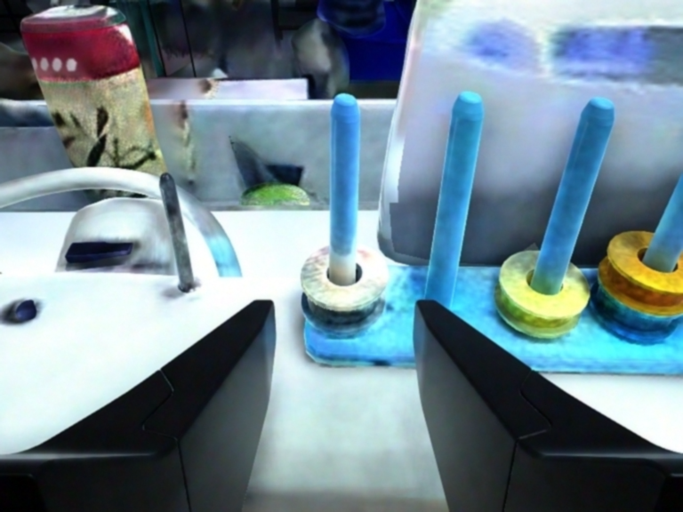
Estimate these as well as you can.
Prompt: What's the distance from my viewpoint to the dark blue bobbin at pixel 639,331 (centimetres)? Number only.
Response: 13.1

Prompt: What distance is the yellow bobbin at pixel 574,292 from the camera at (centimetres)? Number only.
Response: 13.1

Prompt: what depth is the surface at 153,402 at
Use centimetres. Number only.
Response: 6.8

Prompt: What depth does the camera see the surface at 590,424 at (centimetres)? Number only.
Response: 6.3

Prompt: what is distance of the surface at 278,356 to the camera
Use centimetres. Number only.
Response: 13.5

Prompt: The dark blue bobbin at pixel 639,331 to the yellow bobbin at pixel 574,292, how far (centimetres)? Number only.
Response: 1.9

